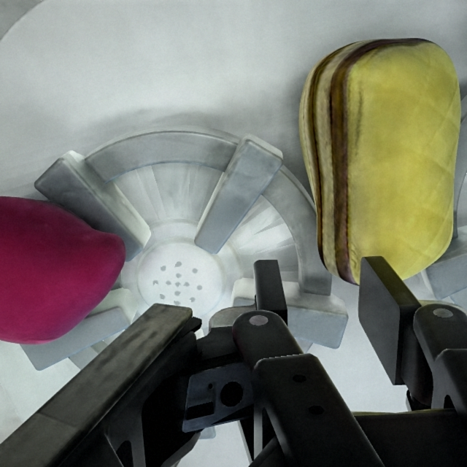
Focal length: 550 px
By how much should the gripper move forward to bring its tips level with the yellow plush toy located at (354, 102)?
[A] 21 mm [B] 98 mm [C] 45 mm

A

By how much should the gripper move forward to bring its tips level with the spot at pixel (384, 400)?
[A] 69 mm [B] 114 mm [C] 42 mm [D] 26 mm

A

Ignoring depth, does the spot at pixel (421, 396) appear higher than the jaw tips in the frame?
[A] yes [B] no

B

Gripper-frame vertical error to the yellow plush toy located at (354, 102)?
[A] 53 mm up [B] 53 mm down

A

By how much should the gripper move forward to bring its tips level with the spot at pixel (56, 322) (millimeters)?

22 mm

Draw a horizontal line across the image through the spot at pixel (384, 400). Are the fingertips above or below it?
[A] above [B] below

A

